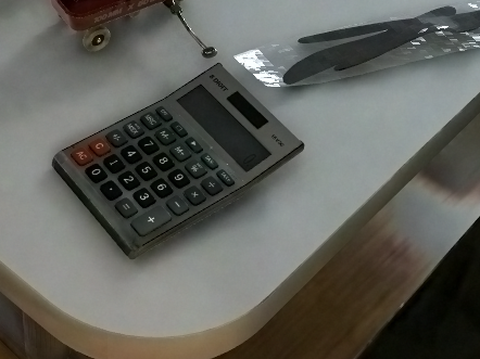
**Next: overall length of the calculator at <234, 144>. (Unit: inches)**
5.7 inches

